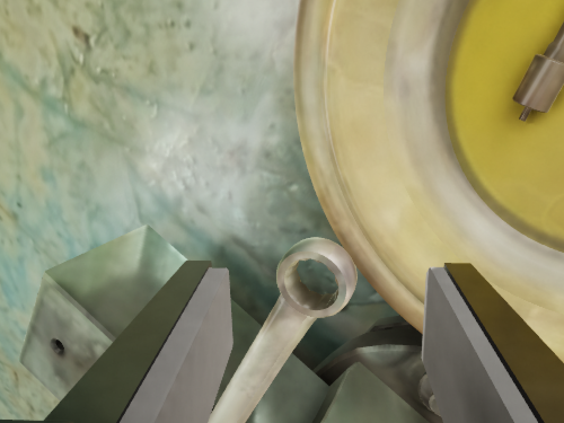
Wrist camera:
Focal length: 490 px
**how far forward must the claw go to be level with the long silver ring wrench
Round it.**
Roughly 6cm

**Tell me the horizontal and vertical moves to align the end effector with the long silver ring wrench. Round it.**
Left by 2cm, then down by 6cm

**Where is the loose nozzle vertically relative to where my hand is pointing, in the wrist camera image? Round it.**
Up by 3cm

**Does the ray from the fingers go within 2cm of the point at (x=322, y=183)? Reply YES or NO.**
YES

**How far must the end effector move forward until its tips are level with the loose nozzle? Round it.**
Roughly 12cm

**Can you confirm the loose nozzle lies to the right of the end effector? Reply YES or NO.**
YES

**Tell me how far the end effector's fingertips are from the point at (x=213, y=218). Round it.**
Roughly 21cm

